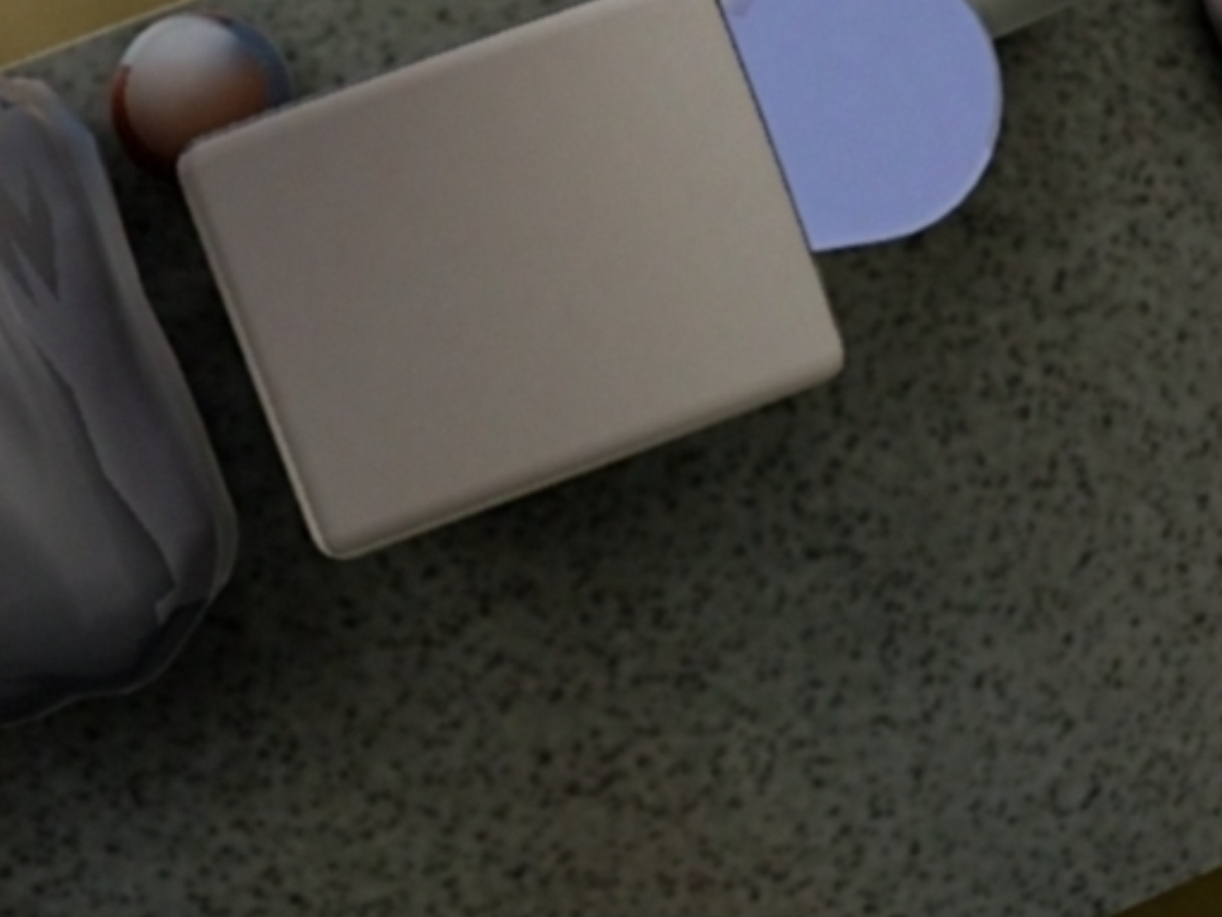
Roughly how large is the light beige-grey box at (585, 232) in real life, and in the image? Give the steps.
Real size ≈ 13.9 cm
Edge pixels: (244, 359), (780, 160)
Size in the image = sqrt((780 - 244)^2 + (359 - 160)^2) = 572 px
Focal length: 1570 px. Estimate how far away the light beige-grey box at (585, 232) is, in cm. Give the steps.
Depth = focal length * real size / size in the image = 1570 * 13.9 / 572 = 38.2 cm
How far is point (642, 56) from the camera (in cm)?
36.6
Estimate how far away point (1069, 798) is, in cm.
58.7
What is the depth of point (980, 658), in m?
0.582
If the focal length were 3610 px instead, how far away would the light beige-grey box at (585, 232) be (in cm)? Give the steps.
Depth = focal length * real size / size in the image = 3610 * 13.9 / 572 = 87.7 cm
